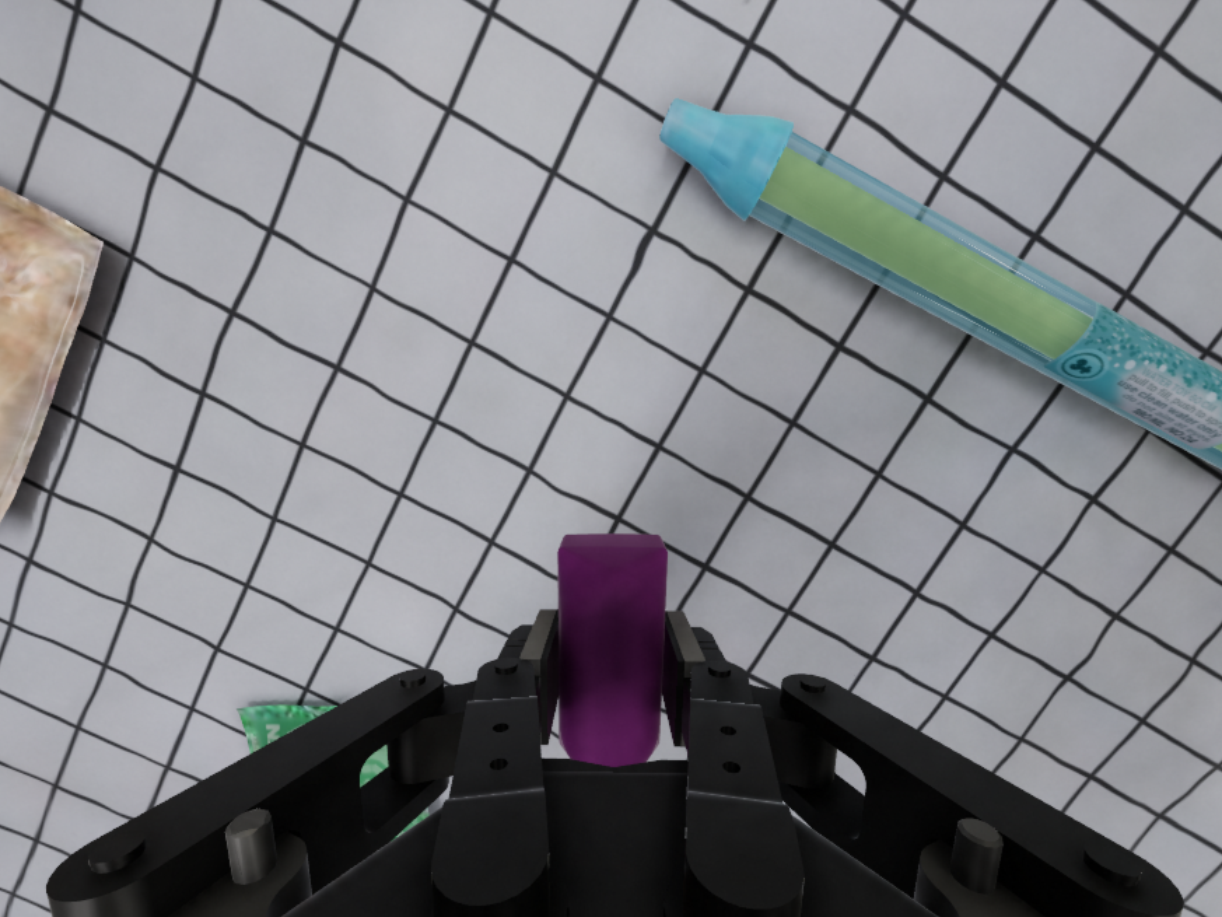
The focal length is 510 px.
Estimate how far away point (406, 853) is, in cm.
6.3
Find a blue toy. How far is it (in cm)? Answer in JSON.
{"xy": [886, 241], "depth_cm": 18.8}
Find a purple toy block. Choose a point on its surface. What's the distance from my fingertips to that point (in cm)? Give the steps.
Where the fingertips would meet: at (611, 650), depth: about 14.9 cm
Purple toy block: at (622, 662), depth: about 12.7 cm
Forward = object depth - fingertip depth = 12.7 - 14.9 = -2.2 cm
Right of the fingertips: about 0.3 cm
Down from the fingertips: about -0.2 cm
Straight-line distance = sqrt(forward^2 + right^2 + down^2) = sqrt((-2.2)^2 + 0.3^2 + (-0.2)^2) = 2.2 cm
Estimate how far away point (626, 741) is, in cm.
13.1
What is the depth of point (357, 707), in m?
0.094
